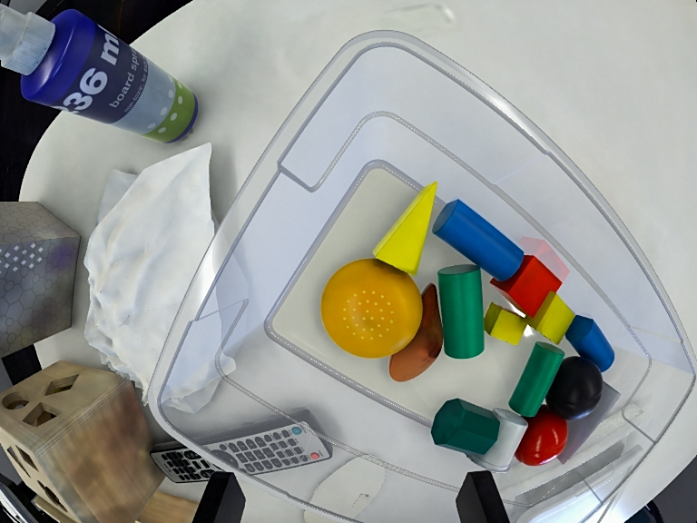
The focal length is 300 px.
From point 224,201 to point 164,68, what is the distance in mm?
145

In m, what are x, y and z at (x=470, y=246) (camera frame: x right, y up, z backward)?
(0.078, 0.010, -0.180)

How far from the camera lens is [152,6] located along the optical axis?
348mm

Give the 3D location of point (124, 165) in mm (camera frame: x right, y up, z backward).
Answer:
(-199, 85, -205)

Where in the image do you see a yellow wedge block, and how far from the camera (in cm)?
[413, 229], 17.7 cm

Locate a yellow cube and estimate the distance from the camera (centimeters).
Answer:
[505,325], 19.3 centimeters

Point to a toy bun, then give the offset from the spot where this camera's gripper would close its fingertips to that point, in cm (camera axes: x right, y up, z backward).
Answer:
[378,291], offset (1.8, 5.6, -9.8)

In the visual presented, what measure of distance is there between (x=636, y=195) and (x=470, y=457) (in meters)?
0.30

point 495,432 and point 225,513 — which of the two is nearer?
point 225,513

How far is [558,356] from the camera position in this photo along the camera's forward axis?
18.8 centimetres

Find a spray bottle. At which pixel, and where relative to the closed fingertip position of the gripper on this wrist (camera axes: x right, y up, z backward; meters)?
[83,55], offset (-0.123, 0.170, 0.014)

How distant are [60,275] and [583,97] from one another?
525mm

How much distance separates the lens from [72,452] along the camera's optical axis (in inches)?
5.18

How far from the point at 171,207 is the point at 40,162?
0.851ft

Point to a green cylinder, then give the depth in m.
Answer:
(542, 372), 0.192 m

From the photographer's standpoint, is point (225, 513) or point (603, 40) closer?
point (225, 513)

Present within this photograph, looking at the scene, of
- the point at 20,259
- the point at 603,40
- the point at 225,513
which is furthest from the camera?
the point at 603,40

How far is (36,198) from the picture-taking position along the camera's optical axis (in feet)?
0.69

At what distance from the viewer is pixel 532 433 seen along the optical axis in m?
0.19

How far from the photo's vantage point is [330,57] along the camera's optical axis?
0.626 feet

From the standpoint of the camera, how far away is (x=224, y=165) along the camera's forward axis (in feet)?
0.67

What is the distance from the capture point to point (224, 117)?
7.83 inches
